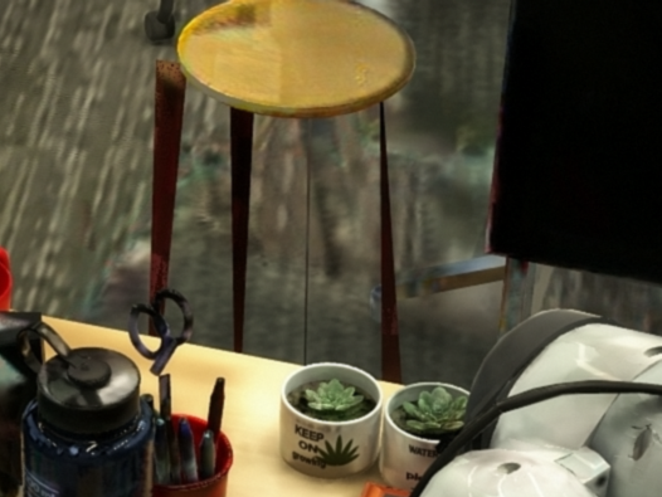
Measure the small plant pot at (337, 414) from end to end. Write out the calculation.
Actual size ≈ 9.5 cm
Edges: (327, 479), (333, 363)
Size in the image = √((333 - 327)² + (479 - 363)²) = 116 px
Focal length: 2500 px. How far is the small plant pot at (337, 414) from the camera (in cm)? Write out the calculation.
Depth = focal length × actual size / size in the image = 2500 × 9.5 / 116 = 204.7 cm
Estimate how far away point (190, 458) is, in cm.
177.5
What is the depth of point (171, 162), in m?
3.095
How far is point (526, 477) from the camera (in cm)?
114.0
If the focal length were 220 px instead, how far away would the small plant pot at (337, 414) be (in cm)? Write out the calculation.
Depth = focal length × actual size / size in the image = 220 × 9.5 / 116 = 18.0 cm
